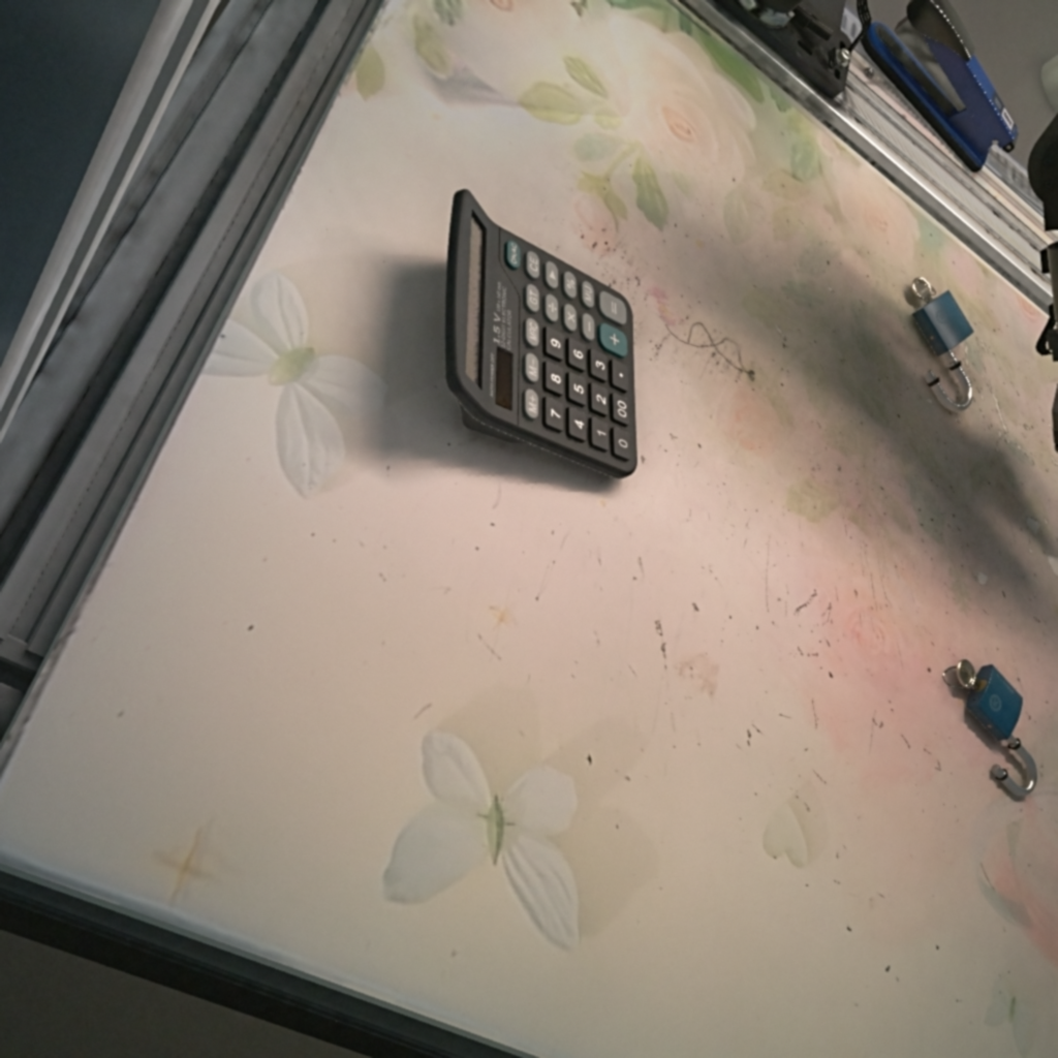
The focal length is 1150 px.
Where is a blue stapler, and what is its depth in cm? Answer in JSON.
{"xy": [928, 36], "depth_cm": 94.0}
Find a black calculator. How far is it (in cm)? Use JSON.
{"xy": [569, 339], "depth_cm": 63.3}
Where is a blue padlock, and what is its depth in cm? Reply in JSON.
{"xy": [999, 711], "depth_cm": 75.3}
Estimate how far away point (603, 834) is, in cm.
56.6
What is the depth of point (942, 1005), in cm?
65.6
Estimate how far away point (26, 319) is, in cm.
9.3
